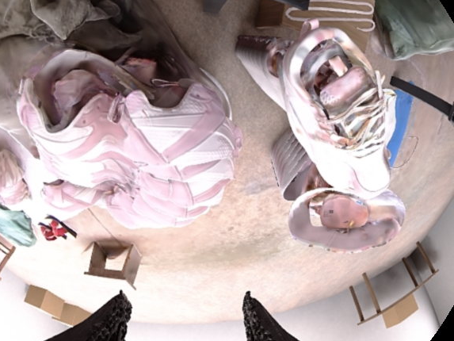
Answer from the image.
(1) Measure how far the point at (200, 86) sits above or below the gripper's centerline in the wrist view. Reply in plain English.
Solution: The up/down move of the end effector in its own frame that lines it up with the point at (200, 86) is 124 mm up.
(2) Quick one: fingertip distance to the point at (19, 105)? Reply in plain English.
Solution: The gap between the jaw tips and the point at (19, 105) is about 235 mm.
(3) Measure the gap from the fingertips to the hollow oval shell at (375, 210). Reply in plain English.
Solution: The hollow oval shell is located 427 mm from the end effector's fingertips.
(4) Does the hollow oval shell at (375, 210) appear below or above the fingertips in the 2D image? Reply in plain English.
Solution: The hollow oval shell at (375, 210) appears above the fingertips in the 2D image.
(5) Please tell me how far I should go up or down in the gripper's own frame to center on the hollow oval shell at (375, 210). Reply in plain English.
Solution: The up/down offset of the hollow oval shell at (375, 210) from the tool axis, in the gripper's own frame, is 73 mm down.
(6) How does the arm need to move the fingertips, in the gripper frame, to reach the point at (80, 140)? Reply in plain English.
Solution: The gripper-frame move from the fingertips to the point at (80, 140) is 116 mm left, 73 mm up and 112 mm forward.
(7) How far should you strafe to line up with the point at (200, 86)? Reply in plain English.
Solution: In the left-right direction, the point at (200, 86) is displaced from the claw by 8 mm right.
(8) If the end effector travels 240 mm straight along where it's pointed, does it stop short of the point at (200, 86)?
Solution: Nope.
